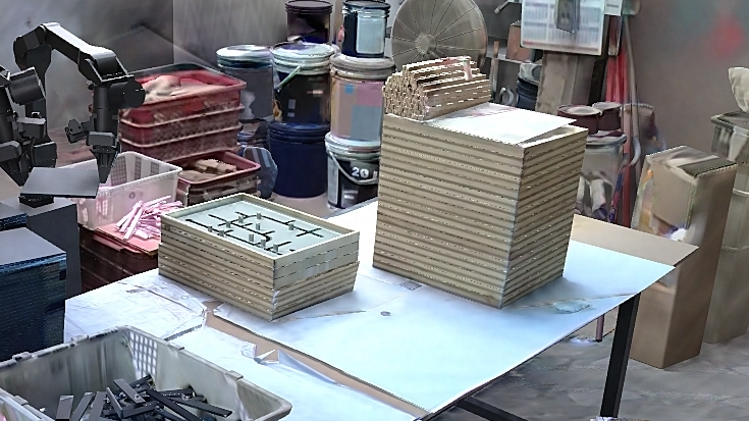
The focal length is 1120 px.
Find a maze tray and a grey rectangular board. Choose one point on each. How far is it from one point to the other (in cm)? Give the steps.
Maze tray: pixel (341, 238), depth ≈ 270.6 cm
Grey rectangular board: pixel (69, 177), depth ≈ 246.4 cm
Gap in the image plane ≈ 62.3 cm
Depth gap = 270.6 - 246.4 = 24.2 cm
Total distance = √(gap in the image plane² + depth gap²) = √(62.3² + 24.2²) = 66.8 cm
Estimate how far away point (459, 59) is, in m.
2.79
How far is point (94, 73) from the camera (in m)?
2.38
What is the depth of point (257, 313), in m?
2.65
